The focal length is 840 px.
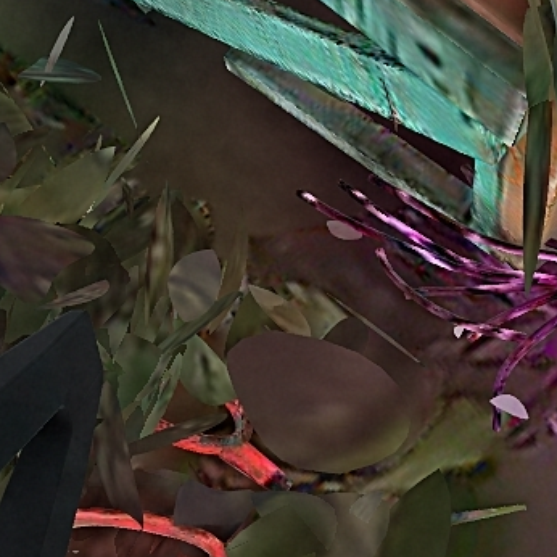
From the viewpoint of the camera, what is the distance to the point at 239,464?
0.410 meters

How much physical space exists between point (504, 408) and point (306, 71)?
167 mm

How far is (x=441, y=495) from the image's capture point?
15.09 inches

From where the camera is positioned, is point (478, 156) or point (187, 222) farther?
point (187, 222)

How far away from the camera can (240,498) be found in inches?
15.84

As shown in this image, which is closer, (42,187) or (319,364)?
(319,364)

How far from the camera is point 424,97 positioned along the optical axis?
27.7 cm

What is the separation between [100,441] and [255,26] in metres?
0.194

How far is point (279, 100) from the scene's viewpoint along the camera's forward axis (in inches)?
16.87

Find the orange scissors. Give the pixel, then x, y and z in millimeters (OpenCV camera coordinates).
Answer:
(103, 514), at (-79, 108, 407)

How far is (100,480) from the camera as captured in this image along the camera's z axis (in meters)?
0.420

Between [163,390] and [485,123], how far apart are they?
9.01 inches

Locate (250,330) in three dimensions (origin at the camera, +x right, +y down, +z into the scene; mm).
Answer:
(-13, 26, 426)

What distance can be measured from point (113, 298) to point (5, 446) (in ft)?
1.051

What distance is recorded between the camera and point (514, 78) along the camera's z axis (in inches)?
8.16

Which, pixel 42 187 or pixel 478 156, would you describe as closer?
pixel 478 156

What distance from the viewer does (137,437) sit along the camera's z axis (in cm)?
40.7

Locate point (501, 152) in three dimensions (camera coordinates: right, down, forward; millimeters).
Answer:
(76, -43, 278)
